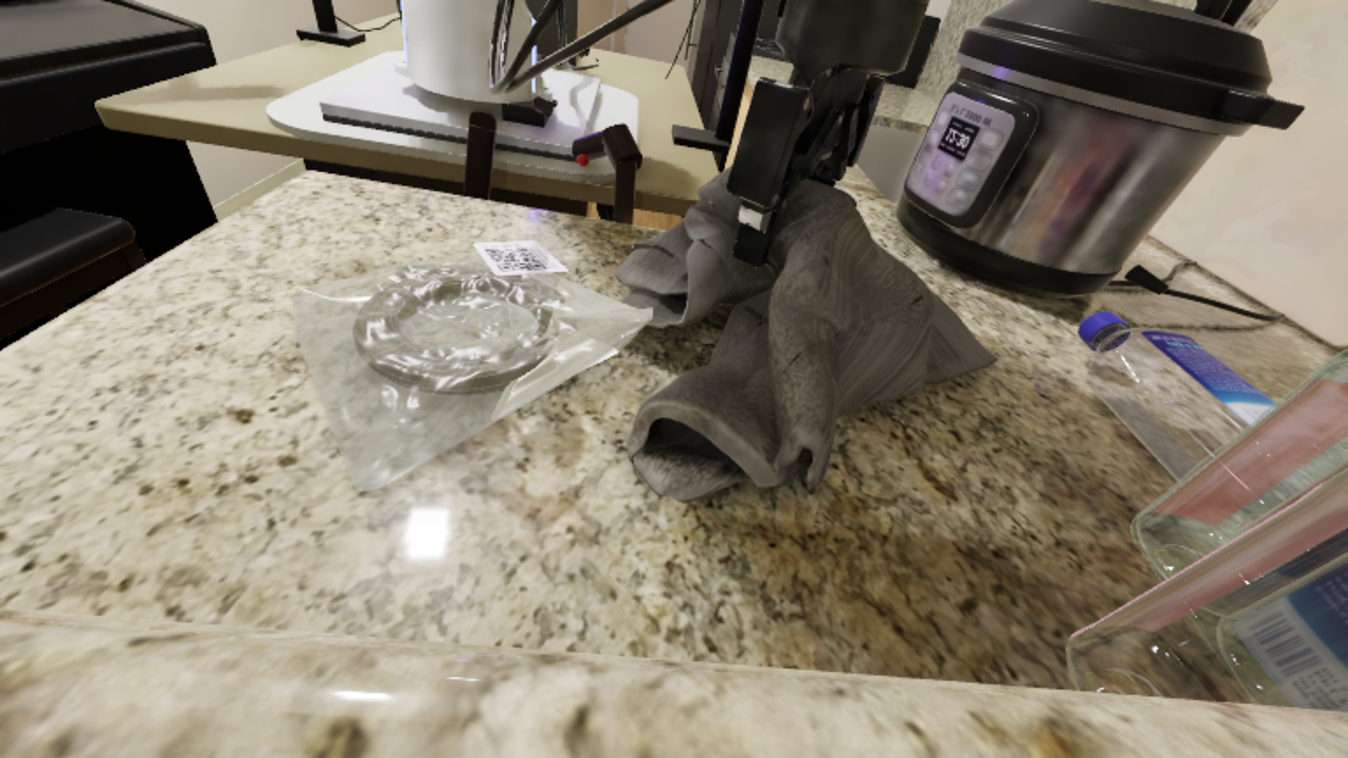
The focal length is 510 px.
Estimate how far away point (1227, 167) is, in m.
0.726
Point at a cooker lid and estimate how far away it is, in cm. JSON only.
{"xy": [1122, 65], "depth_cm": 41.4}
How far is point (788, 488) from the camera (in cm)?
28.4
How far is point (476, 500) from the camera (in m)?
0.244
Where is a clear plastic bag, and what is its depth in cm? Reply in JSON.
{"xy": [437, 360], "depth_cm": 28.5}
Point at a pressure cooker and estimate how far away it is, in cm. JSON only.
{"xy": [1032, 176], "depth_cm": 48.6}
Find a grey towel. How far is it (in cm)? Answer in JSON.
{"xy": [859, 307], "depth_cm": 30.6}
